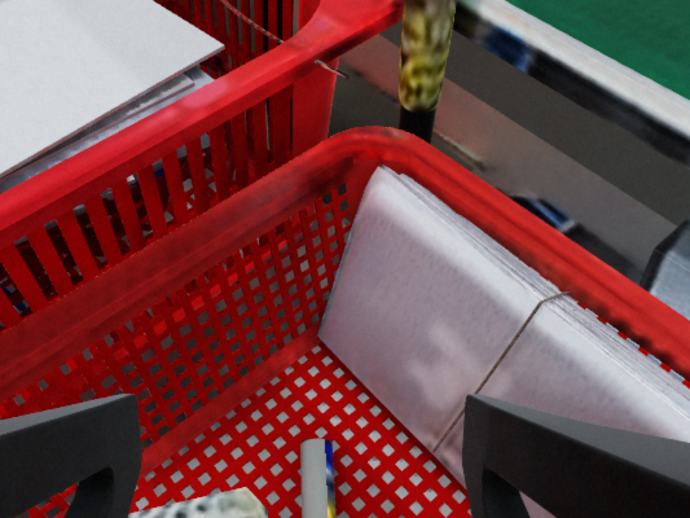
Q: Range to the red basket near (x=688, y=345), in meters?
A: 0.206 m
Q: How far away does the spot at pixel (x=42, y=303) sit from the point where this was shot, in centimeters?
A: 22.5 cm
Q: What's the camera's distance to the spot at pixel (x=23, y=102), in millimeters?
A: 206 mm
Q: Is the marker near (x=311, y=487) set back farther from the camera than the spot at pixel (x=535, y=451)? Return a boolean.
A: true
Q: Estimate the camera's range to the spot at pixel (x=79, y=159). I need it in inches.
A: 7.4 in
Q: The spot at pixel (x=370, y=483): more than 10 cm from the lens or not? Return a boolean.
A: true
